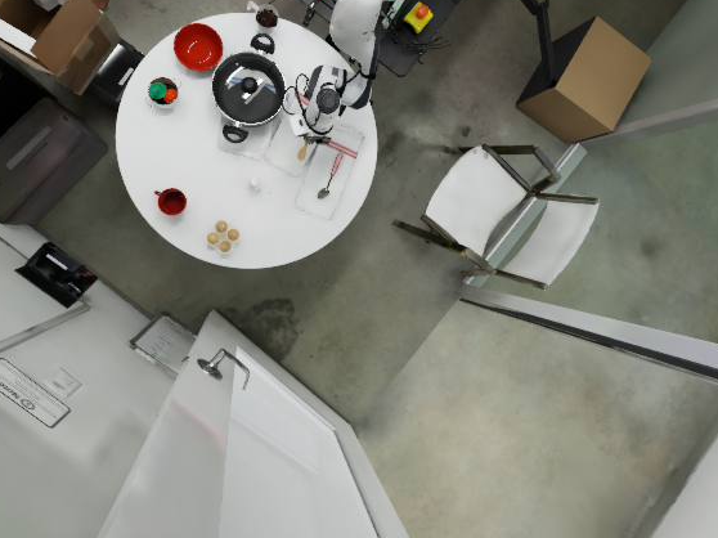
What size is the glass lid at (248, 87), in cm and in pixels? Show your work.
Real size ≈ 24.4 cm
Opposite edges: (221, 60), (275, 114)
Size in the image = √((275 - 221)² + (114 - 60)²) = 76 px
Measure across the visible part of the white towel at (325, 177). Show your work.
Real size ≈ 33.7 cm
Opposite edges: (311, 213), (346, 127)
Size in the image = √((346 - 311)² + (213 - 127)²) = 93 px
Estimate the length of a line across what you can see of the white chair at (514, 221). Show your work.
Real size ≈ 63.6 cm
Opposite edges: (447, 173), (570, 260)
Size in the image = √((570 - 447)² + (260 - 173)²) = 151 px
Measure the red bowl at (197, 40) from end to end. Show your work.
Real size ≈ 16.4 cm
Opposite edges: (173, 46), (223, 46)
Size in the image = 223 - 173 = 50 px
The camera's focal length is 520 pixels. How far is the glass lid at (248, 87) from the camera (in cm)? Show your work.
Distance from the camera = focal length × real size / size in the image = 520 × 24.4 / 76 = 166.9 cm
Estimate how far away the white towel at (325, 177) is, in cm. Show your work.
Distance from the camera = focal length × real size / size in the image = 520 × 33.7 / 93 = 188.4 cm
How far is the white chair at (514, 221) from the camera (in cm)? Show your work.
Distance from the camera = focal length × real size / size in the image = 520 × 63.6 / 151 = 219.0 cm
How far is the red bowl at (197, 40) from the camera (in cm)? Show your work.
Distance from the camera = focal length × real size / size in the image = 520 × 16.4 / 50 = 170.6 cm
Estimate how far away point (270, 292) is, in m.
2.551
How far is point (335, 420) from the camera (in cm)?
243.2
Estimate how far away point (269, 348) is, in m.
2.549
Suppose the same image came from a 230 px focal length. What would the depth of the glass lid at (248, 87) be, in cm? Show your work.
Distance from the camera = focal length × real size / size in the image = 230 × 24.4 / 76 = 73.8 cm
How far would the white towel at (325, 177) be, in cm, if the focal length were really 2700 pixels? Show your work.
Distance from the camera = focal length × real size / size in the image = 2700 × 33.7 / 93 = 978.4 cm
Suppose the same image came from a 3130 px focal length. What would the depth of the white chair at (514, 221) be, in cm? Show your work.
Distance from the camera = focal length × real size / size in the image = 3130 × 63.6 / 151 = 1318.3 cm
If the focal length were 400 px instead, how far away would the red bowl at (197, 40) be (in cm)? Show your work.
Distance from the camera = focal length × real size / size in the image = 400 × 16.4 / 50 = 131.2 cm
